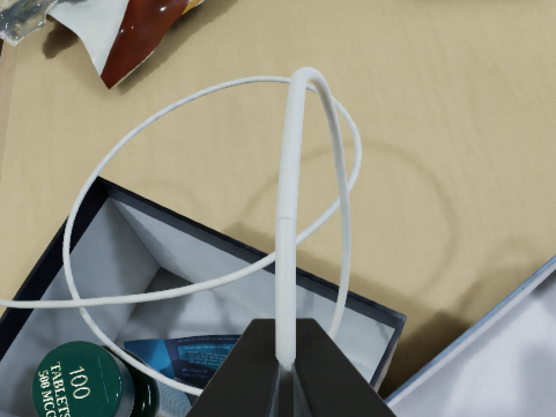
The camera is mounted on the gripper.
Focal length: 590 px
[request] quick q: the spot at pixel (x=213, y=345) under 0.45m from the cam?
[reply] Yes.
[request] How far is the spot at pixel (x=262, y=91) from where the picture was taken? A rough figure will do.
[reply] Approximately 0.41m.
[request] Along the viewing direction, how far away is the spot at pixel (x=8, y=290)? A rough figure will do.
[reply] Approximately 0.35m.
[request] Need the closer of the white cable near (x=286, y=325) and the spot at pixel (x=241, y=141) to the camera.
[reply] The white cable near (x=286, y=325).
[request] What's the depth of the spot at pixel (x=34, y=248) in this frame? A rough figure will do.
[reply] Approximately 0.37m.
[request] depth from camera for the spot at pixel (x=486, y=143)
A rough figure will do.
[reply] Approximately 0.37m.
[request] The spot at pixel (x=41, y=112) is less than 0.32m from camera, true?
[reply] No.
